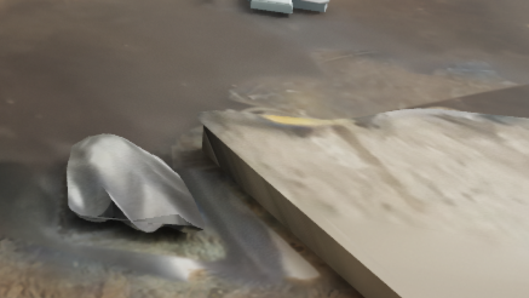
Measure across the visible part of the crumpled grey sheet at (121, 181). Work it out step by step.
Actual span ≈ 6.6 cm
Edge pixels: (66, 171), (192, 195)
Span in pixels = √((192 - 66)² + (195 - 171)²) = 128 px
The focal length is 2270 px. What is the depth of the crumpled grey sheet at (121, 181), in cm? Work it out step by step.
Depth = focal length × actual span / span in pixels = 2270 × 6.6 / 128 = 117.0 cm
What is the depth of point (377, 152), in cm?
116.0
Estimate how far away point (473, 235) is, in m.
1.063
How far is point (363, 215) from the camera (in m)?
1.079
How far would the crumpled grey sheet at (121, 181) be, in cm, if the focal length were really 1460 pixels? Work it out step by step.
Depth = focal length × actual span / span in pixels = 1460 × 6.6 / 128 = 75.3 cm
